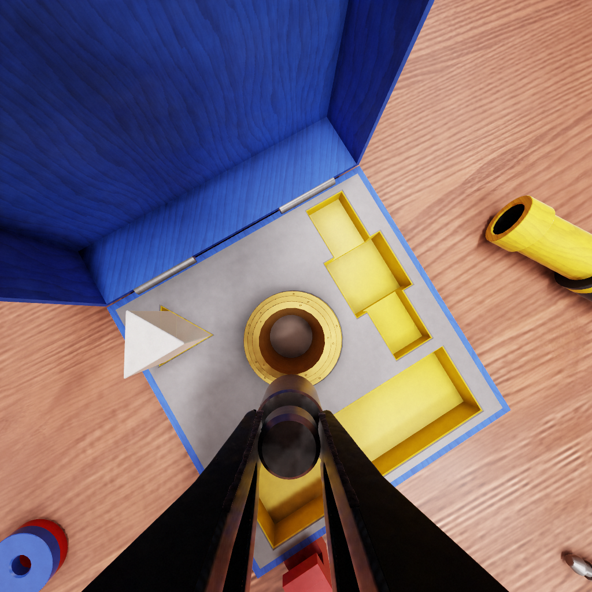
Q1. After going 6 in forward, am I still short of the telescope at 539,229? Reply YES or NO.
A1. NO

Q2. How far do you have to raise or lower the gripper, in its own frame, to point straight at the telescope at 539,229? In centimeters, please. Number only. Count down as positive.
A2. -5.9

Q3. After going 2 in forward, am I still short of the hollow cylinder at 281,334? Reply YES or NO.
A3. YES

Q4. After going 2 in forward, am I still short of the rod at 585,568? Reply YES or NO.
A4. NO

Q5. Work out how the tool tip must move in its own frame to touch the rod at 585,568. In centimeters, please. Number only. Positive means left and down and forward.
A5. (-19.4, 15.4, 2.5)

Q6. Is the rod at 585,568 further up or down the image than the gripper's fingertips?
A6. down

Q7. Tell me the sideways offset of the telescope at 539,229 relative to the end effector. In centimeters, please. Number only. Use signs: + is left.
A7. -15.4

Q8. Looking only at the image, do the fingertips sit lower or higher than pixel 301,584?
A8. higher

